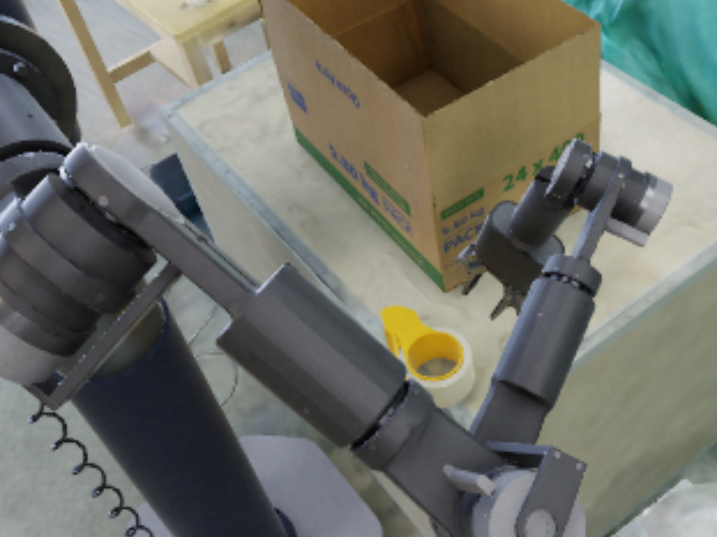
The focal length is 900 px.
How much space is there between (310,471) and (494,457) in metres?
1.274

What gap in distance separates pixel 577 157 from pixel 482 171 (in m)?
0.365

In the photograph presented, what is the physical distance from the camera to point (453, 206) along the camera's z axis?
1.170m

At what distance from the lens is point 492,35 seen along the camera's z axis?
4.504ft

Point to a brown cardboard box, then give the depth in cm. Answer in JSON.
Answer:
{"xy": [370, 38], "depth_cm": 150.0}

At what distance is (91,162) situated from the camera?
622 mm

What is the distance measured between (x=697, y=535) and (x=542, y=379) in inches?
27.78

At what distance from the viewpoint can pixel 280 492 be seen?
74.53 inches

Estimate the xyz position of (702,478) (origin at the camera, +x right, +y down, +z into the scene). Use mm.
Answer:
(703, 429, 1793)

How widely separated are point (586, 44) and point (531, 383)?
1.834 feet

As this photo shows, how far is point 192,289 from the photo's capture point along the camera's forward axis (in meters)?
2.378

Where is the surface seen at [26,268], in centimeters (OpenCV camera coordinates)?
(-22.3, 0.0, 62.2)

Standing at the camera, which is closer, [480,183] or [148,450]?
[480,183]

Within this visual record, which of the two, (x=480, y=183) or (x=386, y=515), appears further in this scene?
(x=386, y=515)

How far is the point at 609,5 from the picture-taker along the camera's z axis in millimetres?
1564

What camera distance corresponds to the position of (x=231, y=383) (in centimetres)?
215.6

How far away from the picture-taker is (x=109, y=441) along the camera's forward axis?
1324 mm
